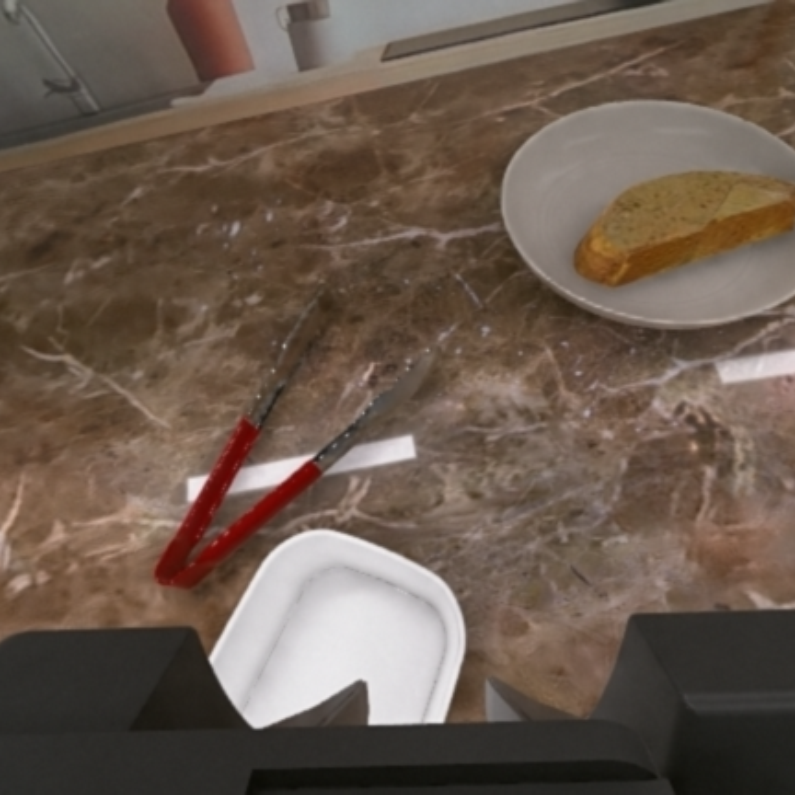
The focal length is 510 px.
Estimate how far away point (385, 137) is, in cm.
52.8
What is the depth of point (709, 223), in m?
0.39
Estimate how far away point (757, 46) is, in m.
0.55
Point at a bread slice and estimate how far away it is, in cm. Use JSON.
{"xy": [637, 223], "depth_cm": 39.4}
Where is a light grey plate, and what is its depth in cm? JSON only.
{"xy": [560, 164], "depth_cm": 46.8}
